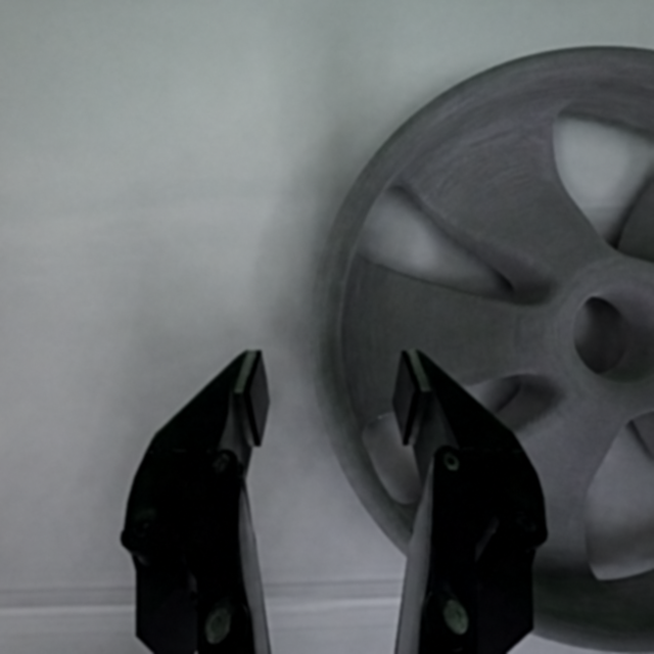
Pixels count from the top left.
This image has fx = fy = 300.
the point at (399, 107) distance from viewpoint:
19cm
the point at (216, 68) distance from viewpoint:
20cm
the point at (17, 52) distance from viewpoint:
20cm
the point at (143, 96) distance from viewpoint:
20cm
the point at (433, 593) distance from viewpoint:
5cm
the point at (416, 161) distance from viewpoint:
17cm
